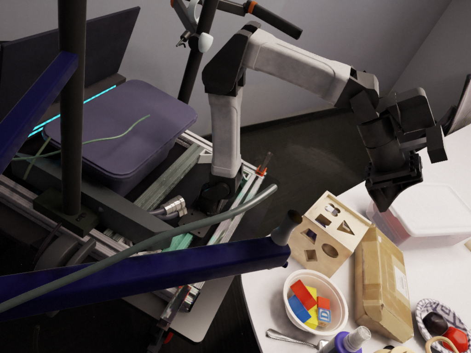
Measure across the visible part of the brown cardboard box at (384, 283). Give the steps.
Physical span: about 13.9 cm
Edges: (355, 287), (407, 281)
Apparent span = sqrt((407 - 355)^2 + (287 - 281)^2) = 52 px
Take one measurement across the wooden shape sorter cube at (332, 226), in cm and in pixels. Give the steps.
Physical span: about 19.5 cm
Edges: (304, 266), (348, 205)
Apparent span = sqrt((348 - 304)^2 + (266 - 205)^2) = 75 px
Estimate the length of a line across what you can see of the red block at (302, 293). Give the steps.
Physical span: about 6.4 cm
Edges: (294, 283), (312, 307)
Apparent span = sqrt((312 - 294)^2 + (307 - 283)^2) = 30 px
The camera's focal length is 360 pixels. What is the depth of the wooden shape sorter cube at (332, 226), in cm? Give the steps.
Depth = focal length * physical span / apparent span = 360 * 19.5 / 75 = 93.6 cm
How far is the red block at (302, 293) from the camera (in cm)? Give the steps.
Depth = focal length * physical span / apparent span = 360 * 6.4 / 30 = 76.8 cm
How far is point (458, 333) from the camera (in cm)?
85.0
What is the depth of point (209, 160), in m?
1.088
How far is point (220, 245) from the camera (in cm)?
29.5
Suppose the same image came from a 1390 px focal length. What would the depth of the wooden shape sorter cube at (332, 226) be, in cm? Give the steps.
Depth = focal length * physical span / apparent span = 1390 * 19.5 / 75 = 361.4 cm
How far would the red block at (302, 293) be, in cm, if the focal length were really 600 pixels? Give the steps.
Depth = focal length * physical span / apparent span = 600 * 6.4 / 30 = 128.0 cm
